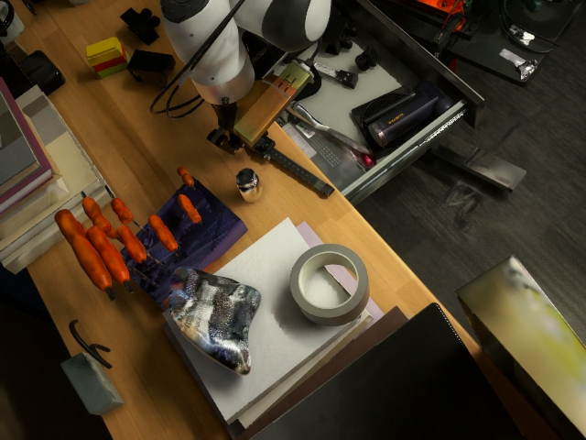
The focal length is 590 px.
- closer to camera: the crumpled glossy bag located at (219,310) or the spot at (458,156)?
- the crumpled glossy bag located at (219,310)
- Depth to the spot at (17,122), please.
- approximately 98.9 centimetres
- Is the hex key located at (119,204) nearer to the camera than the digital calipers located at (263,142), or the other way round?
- the hex key
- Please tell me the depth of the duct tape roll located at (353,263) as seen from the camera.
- approximately 78.9 centimetres
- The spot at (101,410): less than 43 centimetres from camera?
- no
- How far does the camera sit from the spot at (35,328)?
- approximately 160.7 centimetres
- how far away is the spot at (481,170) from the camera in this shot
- approximately 186.2 centimetres
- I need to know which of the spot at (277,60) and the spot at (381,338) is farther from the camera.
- the spot at (277,60)
